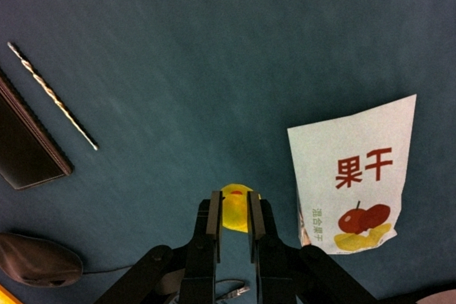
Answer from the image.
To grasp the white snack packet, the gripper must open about 4.0 in.
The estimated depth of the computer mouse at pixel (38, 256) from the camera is 11.1 in.
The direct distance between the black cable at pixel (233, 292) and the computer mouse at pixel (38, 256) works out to 9.9 in.
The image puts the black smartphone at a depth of 9.0 in.
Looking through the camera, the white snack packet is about 8.2 in away.
